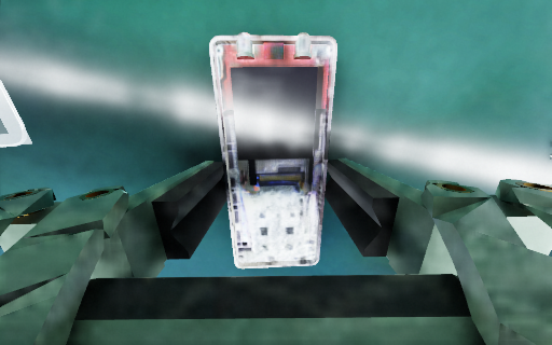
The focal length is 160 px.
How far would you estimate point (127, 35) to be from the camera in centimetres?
9.3

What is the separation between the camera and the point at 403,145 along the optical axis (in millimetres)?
108

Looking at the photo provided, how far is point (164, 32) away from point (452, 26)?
159 millimetres

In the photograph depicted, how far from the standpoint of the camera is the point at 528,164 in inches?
4.36

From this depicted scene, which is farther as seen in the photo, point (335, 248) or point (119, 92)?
point (335, 248)

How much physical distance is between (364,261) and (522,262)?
5.76 inches

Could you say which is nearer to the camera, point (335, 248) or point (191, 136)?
point (191, 136)

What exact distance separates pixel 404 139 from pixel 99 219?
14.4 centimetres

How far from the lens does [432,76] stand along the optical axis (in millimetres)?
96

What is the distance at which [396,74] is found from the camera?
0.315ft

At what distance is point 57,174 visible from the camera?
120mm

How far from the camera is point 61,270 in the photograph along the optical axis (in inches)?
0.73

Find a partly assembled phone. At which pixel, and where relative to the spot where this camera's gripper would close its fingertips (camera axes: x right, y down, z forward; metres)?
(280, 208), offset (0.003, 0.021, -0.002)

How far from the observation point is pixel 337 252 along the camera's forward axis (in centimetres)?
13.7

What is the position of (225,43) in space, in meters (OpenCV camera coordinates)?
(-0.023, -0.058, 0.073)

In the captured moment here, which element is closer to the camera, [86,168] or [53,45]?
[53,45]

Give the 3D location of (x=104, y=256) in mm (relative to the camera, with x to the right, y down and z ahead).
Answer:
(-40, 20, 38)

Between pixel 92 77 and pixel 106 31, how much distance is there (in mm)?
28
